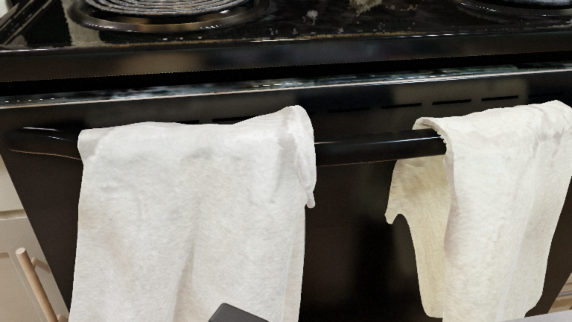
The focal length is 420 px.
Comparing how far the spot at pixel <330, 76> and the spot at pixel <372, 5> are from the camera, the nearer is the spot at pixel <330, 76>.
The photo places the spot at pixel <364, 253> at a depth of 562 mm.
Judging by eye, the spot at pixel <495, 36> is 423 mm from the camera.
In the comparison between the spot at pixel <553, 214> and the spot at pixel <35, 83>, the closer to the camera is the spot at pixel <35, 83>.
The camera sees the spot at pixel <98, 170> at a depth of 364 mm.
